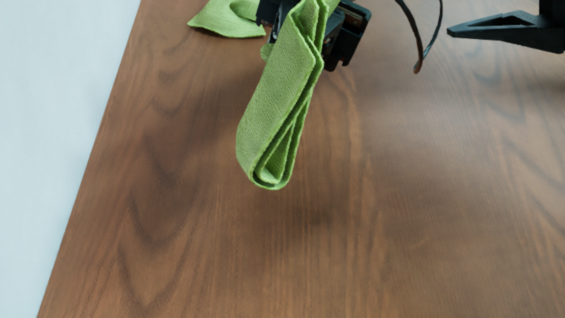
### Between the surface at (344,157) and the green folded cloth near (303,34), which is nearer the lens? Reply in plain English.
The green folded cloth near (303,34) sits closer.

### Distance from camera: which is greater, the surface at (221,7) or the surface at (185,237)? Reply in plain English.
My answer is the surface at (221,7).

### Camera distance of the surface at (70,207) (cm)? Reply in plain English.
Its depth is about 74.5 cm.

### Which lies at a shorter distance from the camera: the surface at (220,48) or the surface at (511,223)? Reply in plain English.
The surface at (511,223) sits closer.

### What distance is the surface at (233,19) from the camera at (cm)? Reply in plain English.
Roughly 105.3 cm from the viewpoint.

